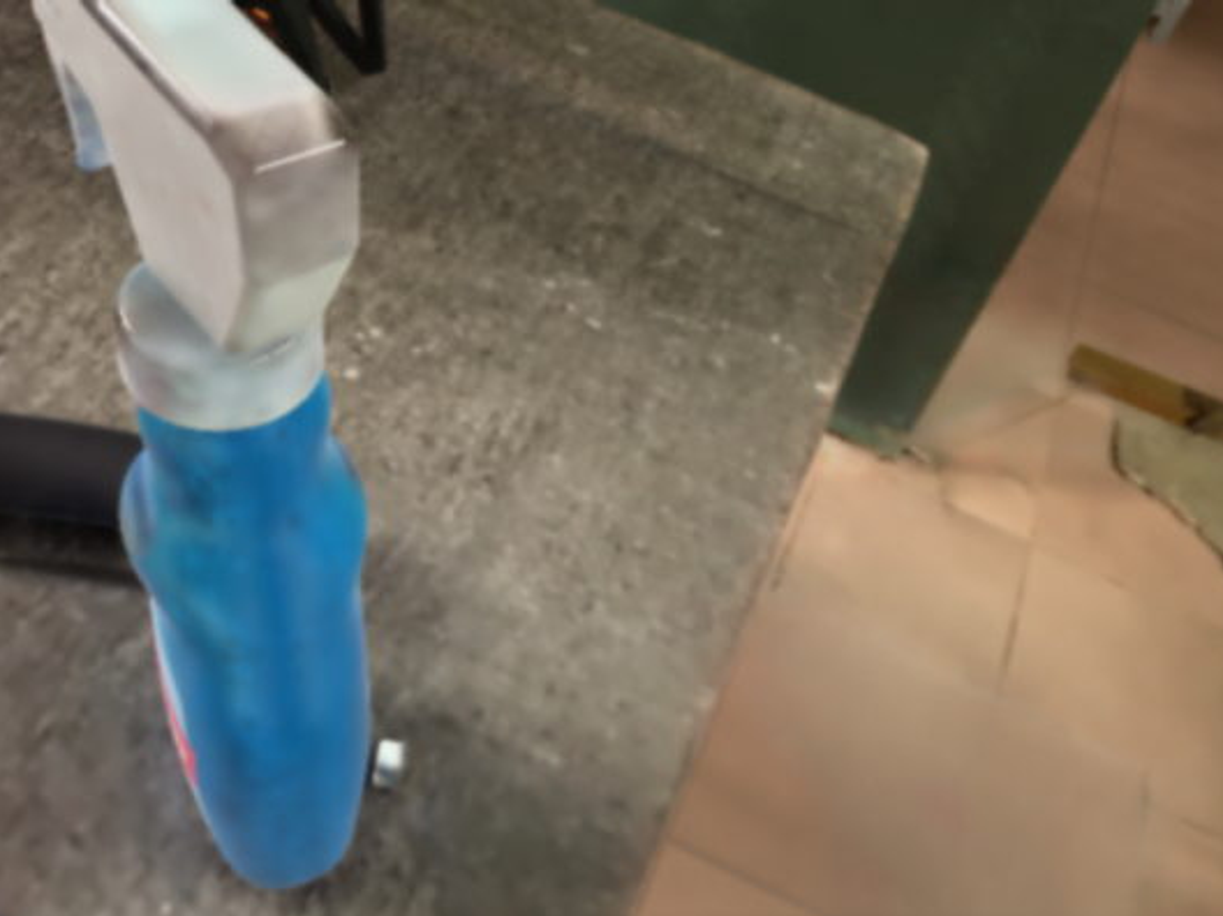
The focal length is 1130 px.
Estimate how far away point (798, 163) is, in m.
0.609
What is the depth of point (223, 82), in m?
0.155
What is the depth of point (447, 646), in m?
0.396
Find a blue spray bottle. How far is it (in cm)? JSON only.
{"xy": [253, 718], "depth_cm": 25.1}
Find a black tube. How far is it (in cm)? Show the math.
Location: (33, 468)
Edges: (21, 513), (29, 414)
Size in pixels = √((29 - 21)² + (513 - 414)²) = 99 px
Physical size ≈ 3.4 cm
Distance = focal length × physical size / size in pixels = 1130 × 3.4 / 99 = 38.8 cm
